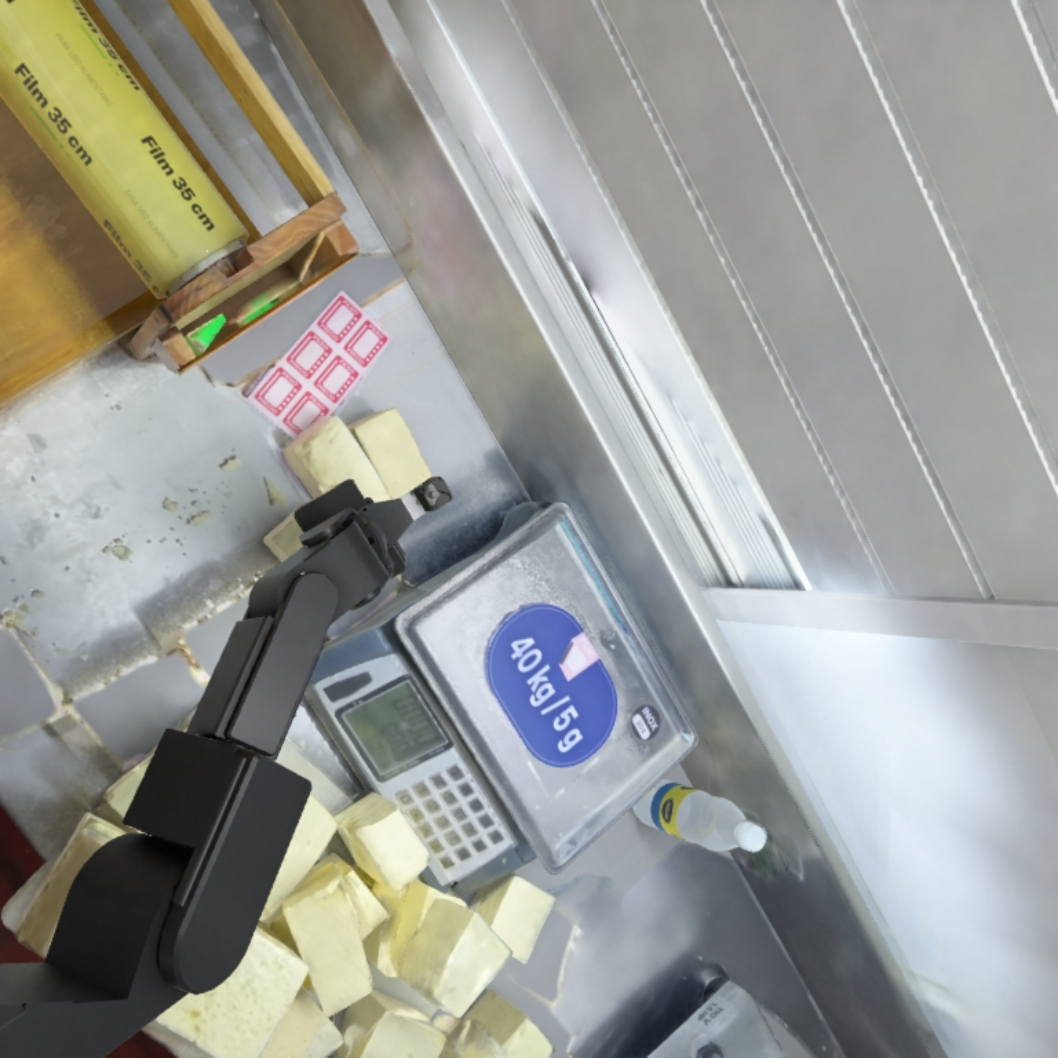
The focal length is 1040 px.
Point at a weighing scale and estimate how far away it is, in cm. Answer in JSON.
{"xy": [539, 674], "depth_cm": 115.1}
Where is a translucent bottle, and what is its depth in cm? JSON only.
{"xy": [714, 830], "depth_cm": 119.0}
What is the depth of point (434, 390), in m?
1.22
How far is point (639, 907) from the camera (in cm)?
133.9
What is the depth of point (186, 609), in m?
1.09
